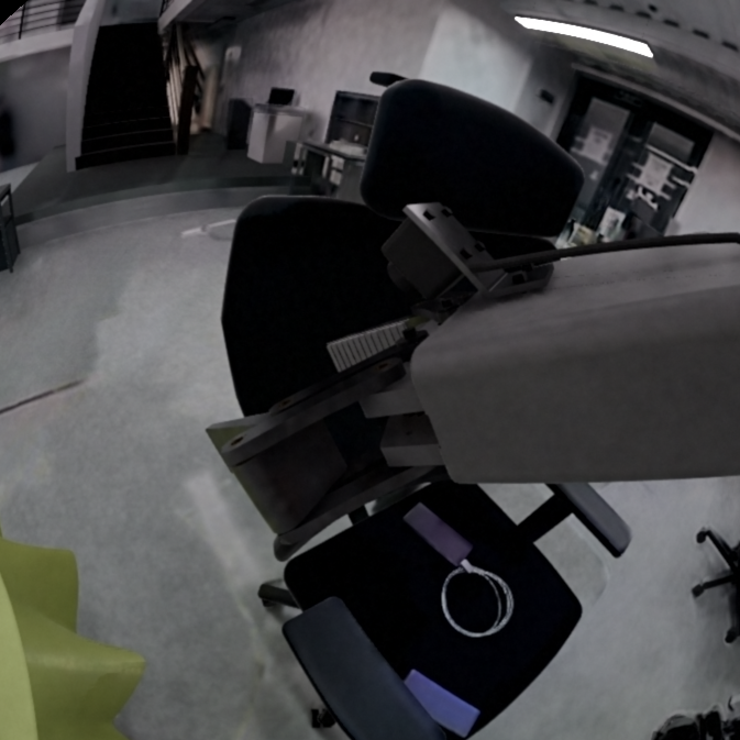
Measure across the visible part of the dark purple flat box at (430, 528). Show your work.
True span ≈ 15.0 cm
Opposite edges: (410, 511), (466, 557)
Apparent span = √((466 − 410)² + (557 − 511)²) = 72 px
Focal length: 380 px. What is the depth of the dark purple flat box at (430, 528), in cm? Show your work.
Distance = focal length × true span / apparent span = 380 × 15.0 / 72 = 79.2 cm
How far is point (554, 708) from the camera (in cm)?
91.9
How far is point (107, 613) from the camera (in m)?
0.81
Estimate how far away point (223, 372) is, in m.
1.59
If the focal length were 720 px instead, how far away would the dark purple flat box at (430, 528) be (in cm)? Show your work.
Distance = focal length × true span / apparent span = 720 × 15.0 / 72 = 150.0 cm
